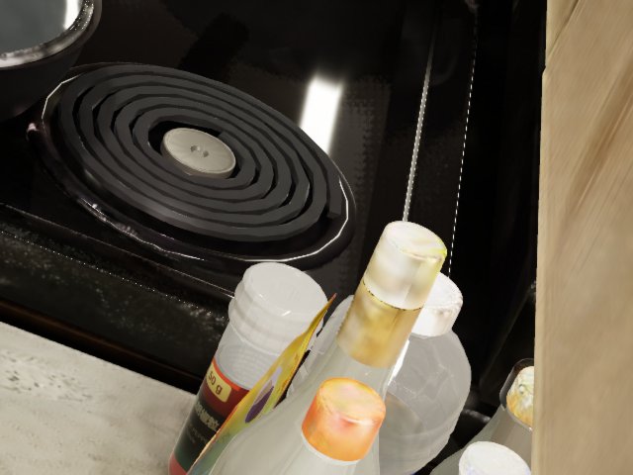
Query: How far away from the viewer does the surface at 578,190 sit?
Result: It's 0.38 meters away.
Query: distance camera the surface at 101,454
Result: It's 1.26 meters away.
Query: Please compare the surface at 608,187 and the surface at 124,254 and say which is nearer to the camera.
Result: Going with the surface at 608,187.
